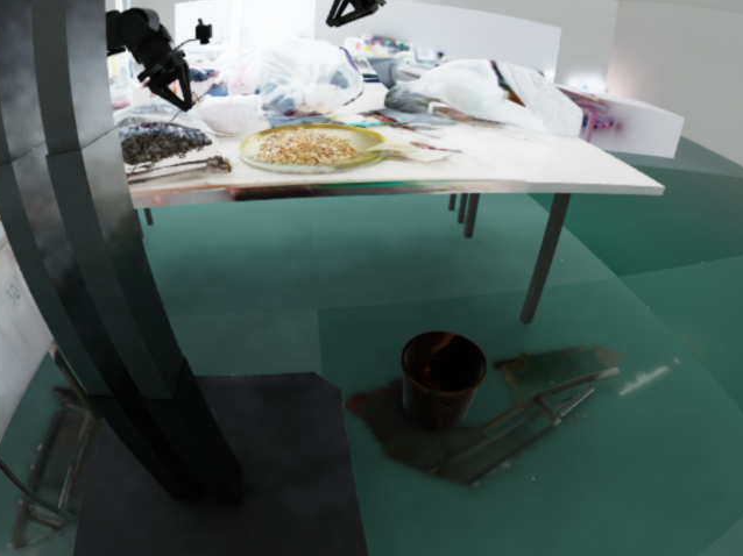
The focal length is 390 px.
[request] Ignore everything else; how wide is the round bucket located at x=461, y=369?
[reply] 0.217 m.
[request] Work out which of the translucent plastic bag located at x=289, y=84 and the cream cloth located at x=396, y=145 is closer to the camera.
[reply] The cream cloth.
[request] Find the distance between the translucent plastic bag located at x=289, y=84 and the round bucket located at x=461, y=369.
[reply] 1.001 m.
